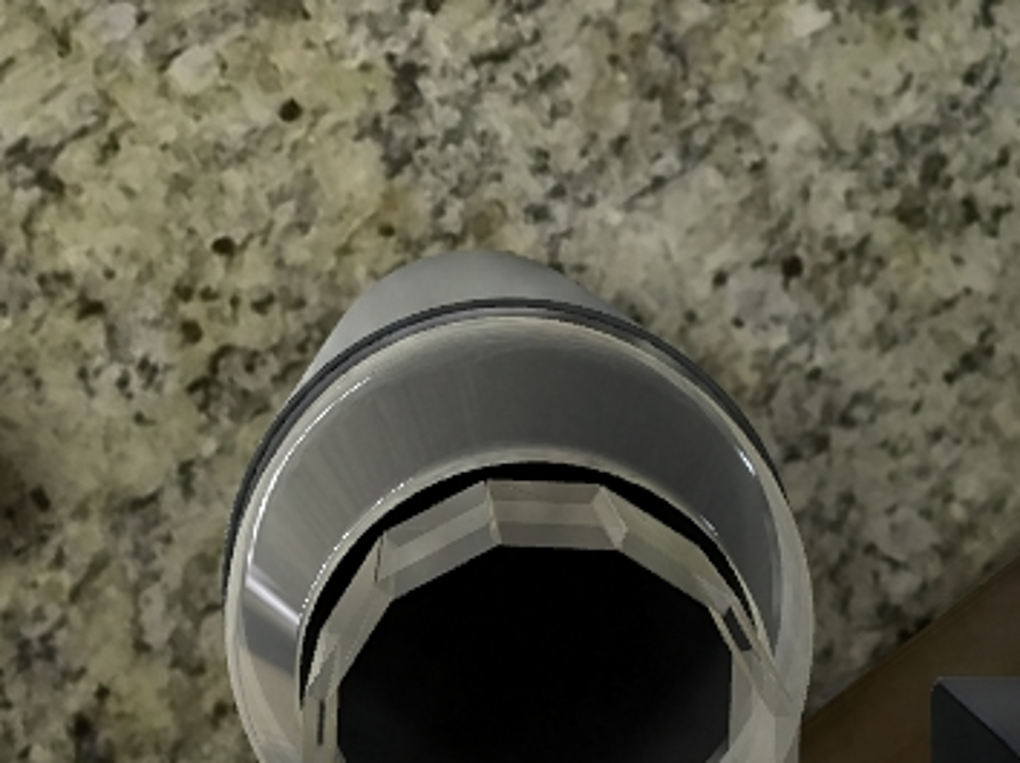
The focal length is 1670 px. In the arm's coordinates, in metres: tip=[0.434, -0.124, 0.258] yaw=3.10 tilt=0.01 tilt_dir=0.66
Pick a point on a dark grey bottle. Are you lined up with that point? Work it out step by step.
Dark grey bottle: pixel (511, 571)
Where the gripper would land: (436, 424)
Gap right in the picture ≈ 0.015 m
Gap up in the picture ≈ -0.030 m
Picture right, in the arm's axes = (cos(yaw), sin(yaw)) = (cos(3.10), sin(3.10)) = (-0.999, 0.042)
Picture up, in the arm's axes = (-sin(yaw), cos(yaw)) = (-0.042, -0.999)
Move = gap right × picture right + gap up × picture up = 0.015 × (-0.999, 0.042) + (-0.030) × (-0.042, -0.999) = (-0.014, 0.031) m
New position = tip + move = (0.434, -0.124) + (-0.014, 0.031) = (0.420, -0.093) m
Distance to move = √((-0.014)² + 0.031²) = 0.034 m
Lined up (within 0.02 m)? 0.034 ≥ 0.02, so no
